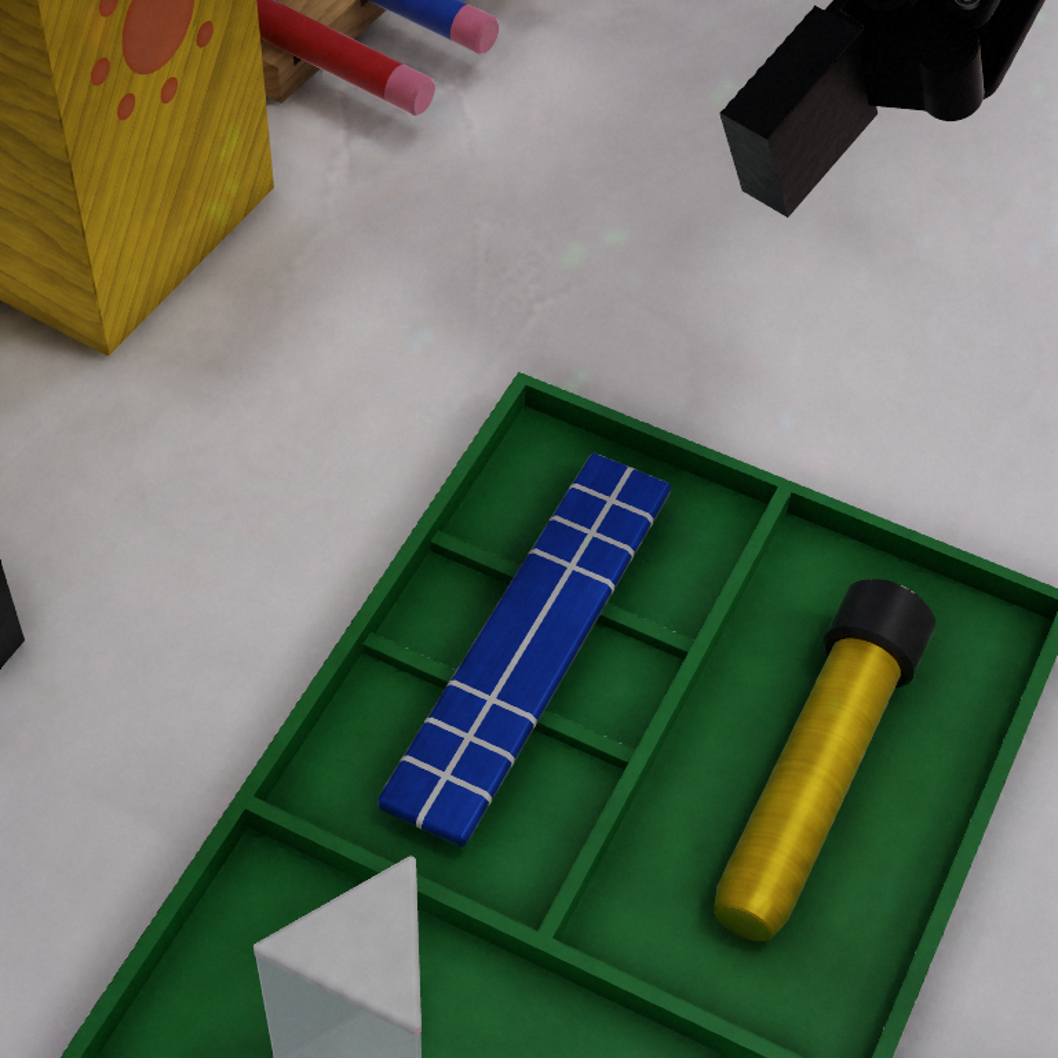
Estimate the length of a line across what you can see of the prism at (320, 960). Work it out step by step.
Actual size ≈ 2.2 cm
Edges: (256, 962), (418, 957)
Apparent size = √((418 - 256)² + (962 - 957)²) = 162 px
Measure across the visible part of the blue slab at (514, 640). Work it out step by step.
Actual size ≈ 1.6 cm
Edges: (485, 623), (567, 671)
Apparent size = √((567 - 485)² + (671 - 623)²) = 95 px
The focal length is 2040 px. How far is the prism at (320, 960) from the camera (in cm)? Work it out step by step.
Distance = focal length × actual size / apparent size = 2040 × 2.2 / 162 = 27.7 cm
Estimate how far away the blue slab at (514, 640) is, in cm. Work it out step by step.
Distance = focal length × actual size / apparent size = 2040 × 1.6 / 95 = 34.4 cm
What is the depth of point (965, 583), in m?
0.357
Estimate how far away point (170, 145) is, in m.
0.371
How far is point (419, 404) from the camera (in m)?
0.382
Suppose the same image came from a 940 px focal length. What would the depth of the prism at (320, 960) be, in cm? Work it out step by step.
Distance = focal length × actual size / apparent size = 940 × 2.2 / 162 = 12.8 cm
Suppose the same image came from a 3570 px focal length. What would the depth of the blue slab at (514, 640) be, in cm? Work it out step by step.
Distance = focal length × actual size / apparent size = 3570 × 1.6 / 95 = 60.1 cm
